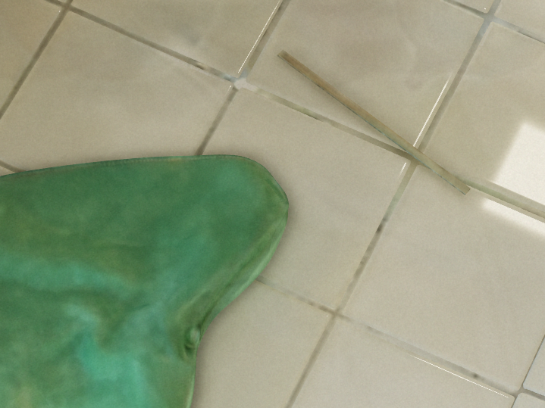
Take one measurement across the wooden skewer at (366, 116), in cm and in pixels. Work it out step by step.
True size ~ 14.0 cm
Edges: (279, 52), (467, 191)
Apparent size = sqrt((467 - 279)**2 + (191 - 52)**2) = 234 px
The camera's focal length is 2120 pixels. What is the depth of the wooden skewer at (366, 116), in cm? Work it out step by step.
Distance from the camera = focal length * true size / apparent size = 2120 * 14.0 / 234 = 126.8 cm
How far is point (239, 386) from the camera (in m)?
1.158
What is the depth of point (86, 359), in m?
1.143
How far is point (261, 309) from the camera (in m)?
1.179
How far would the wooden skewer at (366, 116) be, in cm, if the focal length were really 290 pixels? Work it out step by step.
Distance from the camera = focal length * true size / apparent size = 290 * 14.0 / 234 = 17.4 cm
